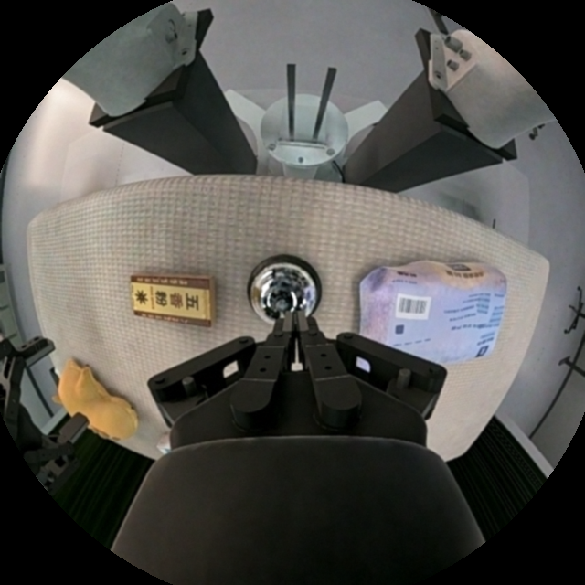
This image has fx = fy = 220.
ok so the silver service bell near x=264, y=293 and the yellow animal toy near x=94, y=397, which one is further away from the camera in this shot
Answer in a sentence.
Between the silver service bell near x=264, y=293 and the yellow animal toy near x=94, y=397, the one lying at greater depth is the yellow animal toy.

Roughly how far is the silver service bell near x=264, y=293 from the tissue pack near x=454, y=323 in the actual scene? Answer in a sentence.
Measured point to point, the silver service bell near x=264, y=293 and the tissue pack near x=454, y=323 are 21.1 cm apart.

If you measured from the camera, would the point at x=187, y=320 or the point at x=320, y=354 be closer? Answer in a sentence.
Comparing the point at x=187, y=320 and the point at x=320, y=354, the smaller distance from the camera belongs to the point at x=320, y=354.

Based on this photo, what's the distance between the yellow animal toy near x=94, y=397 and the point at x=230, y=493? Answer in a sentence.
The direct distance between the yellow animal toy near x=94, y=397 and the point at x=230, y=493 works out to 45.7 cm.

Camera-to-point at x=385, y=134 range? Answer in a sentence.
The point at x=385, y=134 lies at roughly 36.8 cm from the camera.

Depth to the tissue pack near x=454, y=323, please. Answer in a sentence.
In camera coordinates, the tissue pack near x=454, y=323 has a depth of 19.5 cm.

